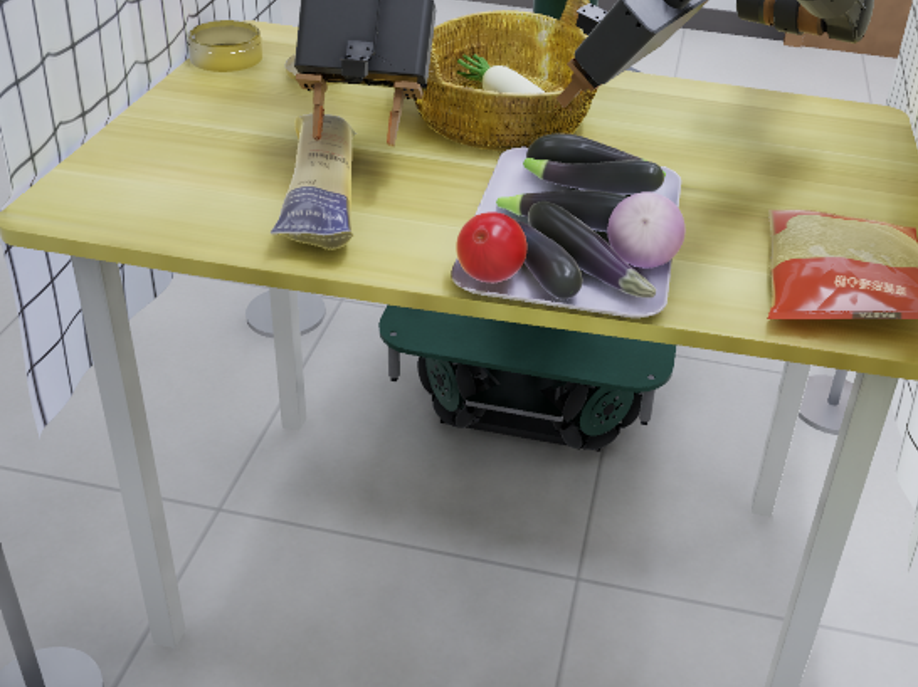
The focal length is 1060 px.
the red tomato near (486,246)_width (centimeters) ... 6.8
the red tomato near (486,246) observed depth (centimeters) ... 101.2
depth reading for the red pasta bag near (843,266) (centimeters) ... 105.7
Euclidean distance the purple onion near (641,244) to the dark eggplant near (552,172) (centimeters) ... 18.7
